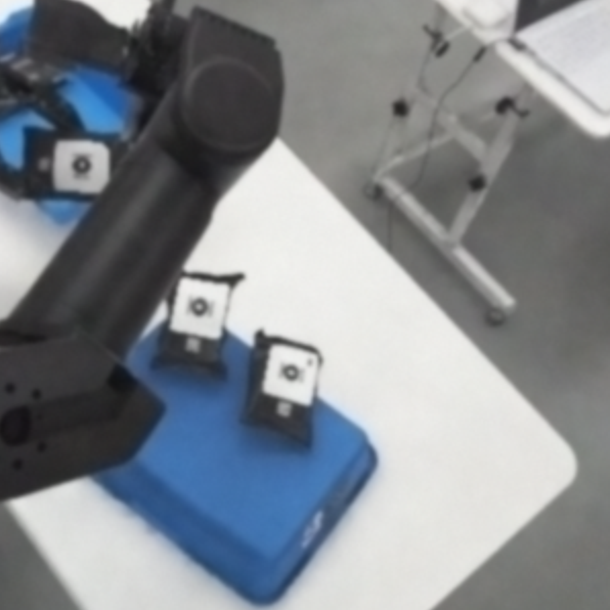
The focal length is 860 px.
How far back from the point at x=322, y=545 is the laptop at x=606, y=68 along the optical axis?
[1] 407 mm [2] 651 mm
2
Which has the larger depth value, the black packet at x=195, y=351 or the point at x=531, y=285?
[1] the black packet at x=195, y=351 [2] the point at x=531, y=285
2
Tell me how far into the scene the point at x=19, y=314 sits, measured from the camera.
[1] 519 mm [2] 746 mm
1
